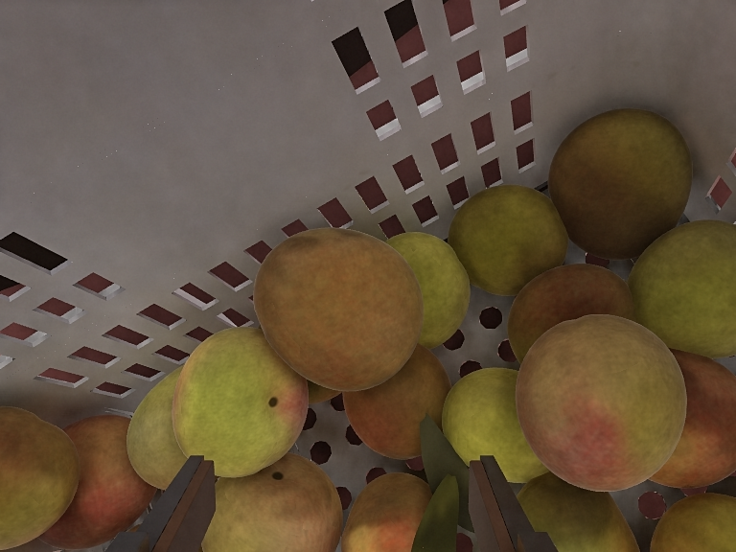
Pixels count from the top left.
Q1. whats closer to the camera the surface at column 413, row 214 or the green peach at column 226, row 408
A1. green peach at column 226, row 408

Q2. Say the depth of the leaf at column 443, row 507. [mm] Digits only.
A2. 261

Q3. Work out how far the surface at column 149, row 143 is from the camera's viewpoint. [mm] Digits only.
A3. 196

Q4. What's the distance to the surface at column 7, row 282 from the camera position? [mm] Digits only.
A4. 339

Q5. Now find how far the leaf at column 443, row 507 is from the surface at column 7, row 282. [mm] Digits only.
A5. 237

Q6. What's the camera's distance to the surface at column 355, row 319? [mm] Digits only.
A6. 234

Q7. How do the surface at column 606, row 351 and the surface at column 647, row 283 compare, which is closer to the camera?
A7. surface at column 606, row 351

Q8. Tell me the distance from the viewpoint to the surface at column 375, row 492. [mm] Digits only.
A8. 276

